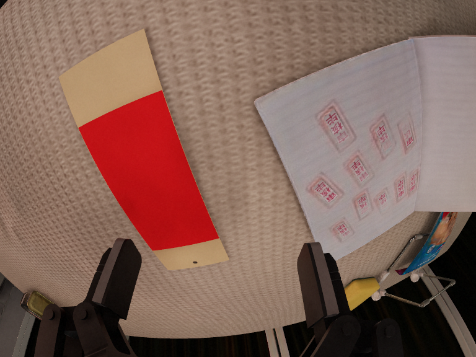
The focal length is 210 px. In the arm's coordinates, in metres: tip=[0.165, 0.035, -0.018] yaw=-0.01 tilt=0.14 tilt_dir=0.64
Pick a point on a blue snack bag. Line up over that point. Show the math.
Blue snack bag: pixel (437, 232)
Going straight down, the gripper lands at: (214, 181)
Error right in the picture ≈ 0.337 m
Error up in the picture ≈ -0.108 m
Picture right, in the arm's axes = (cos(yaw), sin(yaw)) = (cos(-0.01), sin(-0.01)) = (1.000, -0.010)
Picture up, in the arm's axes = (-sin(yaw), cos(yaw)) = (0.010, 1.000)
Move = error right · picture right + error up · picture up = 0.337 · (1.000, -0.010) + (-0.108) · (0.010, 1.000) = (0.336, -0.111) m
Goal = tip + move = (0.165, 0.035) + (0.336, -0.111) = (0.501, -0.076) m
Length of the move = √(0.336² + (-0.111)²) = 0.354 m
Lined up already (within 0.02 m)? 0.354 ≥ 0.02, so no
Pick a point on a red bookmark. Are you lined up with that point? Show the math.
Red bookmark: pixel (157, 165)
Going straight down, the gripper lands at: (214, 181)
Error right in the picture ≈ -0.038 m
Error up in the picture ≈ 0.017 m
Picture right, in the arm's axes = (cos(yaw), sin(yaw)) = (cos(-0.01), sin(-0.01)) = (1.000, -0.010)
Picture up, in the arm's axes = (-sin(yaw), cos(yaw)) = (0.010, 1.000)
Move = error right · picture right + error up · picture up = -0.038 · (1.000, -0.010) + 0.017 · (0.010, 1.000) = (-0.038, 0.017) m
Goal = tip + move = (0.165, 0.035) + (-0.038, 0.017) = (0.127, 0.052) m
Length of the move = √((-0.038)² + 0.017²) = 0.042 m
Lined up (within 0.02 m)? 0.042 ≥ 0.02, so no
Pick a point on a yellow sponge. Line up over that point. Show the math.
Yellow sponge: pixel (359, 286)
Going straight down, the gripper lands at: (214, 181)
Error right in the picture ≈ 0.215 m
Error up in the picture ≈ -0.210 m
Picture right, in the arm's axes = (cos(yaw), sin(yaw)) = (cos(-0.01), sin(-0.01)) = (1.000, -0.010)
Picture up, in the arm's axes = (-sin(yaw), cos(yaw)) = (0.010, 1.000)
Move = error right · picture right + error up · picture up = 0.215 · (1.000, -0.010) + (-0.210) · (0.010, 1.000) = (0.213, -0.212) m
Goal = tip + move = (0.165, 0.035) + (0.213, -0.212) = (0.378, -0.177) m
Length of the move = √(0.213² + (-0.212)²) = 0.301 m
Lined up already (within 0.02 m)? 0.301 ≥ 0.02, so no
